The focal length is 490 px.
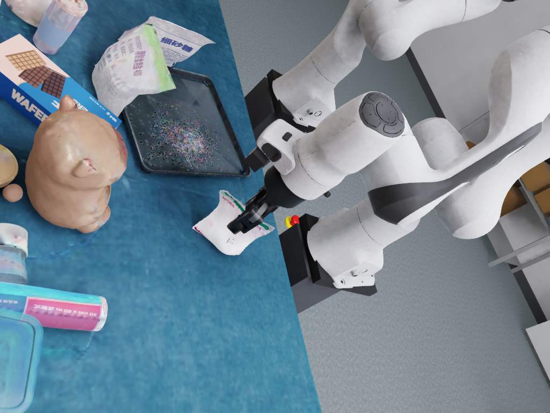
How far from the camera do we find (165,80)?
0.872 metres

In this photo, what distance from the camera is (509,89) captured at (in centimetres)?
66.9

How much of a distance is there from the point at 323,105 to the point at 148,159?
0.616 meters

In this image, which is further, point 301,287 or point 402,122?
point 301,287

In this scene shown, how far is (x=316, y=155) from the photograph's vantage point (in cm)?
67.4

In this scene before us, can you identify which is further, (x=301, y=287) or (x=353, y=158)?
(x=301, y=287)

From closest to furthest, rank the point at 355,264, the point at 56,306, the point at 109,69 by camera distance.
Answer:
the point at 56,306 → the point at 109,69 → the point at 355,264

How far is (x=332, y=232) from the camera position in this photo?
107.6 cm

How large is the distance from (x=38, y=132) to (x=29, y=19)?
0.398 meters

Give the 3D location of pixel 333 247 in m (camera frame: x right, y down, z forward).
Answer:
(0.128, 0.089, 1.071)

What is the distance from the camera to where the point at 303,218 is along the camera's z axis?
45.52 inches

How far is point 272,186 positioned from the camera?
74.8 cm

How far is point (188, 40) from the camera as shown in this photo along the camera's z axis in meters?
1.008

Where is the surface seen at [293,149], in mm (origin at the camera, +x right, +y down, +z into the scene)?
(27, -83, 709)

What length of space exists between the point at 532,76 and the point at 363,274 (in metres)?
0.620

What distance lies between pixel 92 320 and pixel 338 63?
0.903m

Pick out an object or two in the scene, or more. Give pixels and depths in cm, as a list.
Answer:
- clear cylindrical container (55, 38): 86.5 cm
- white bag (119, 63): 89.1 cm
- brown capybara figurine (59, 182): 63.0 cm

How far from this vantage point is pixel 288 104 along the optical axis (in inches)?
53.28
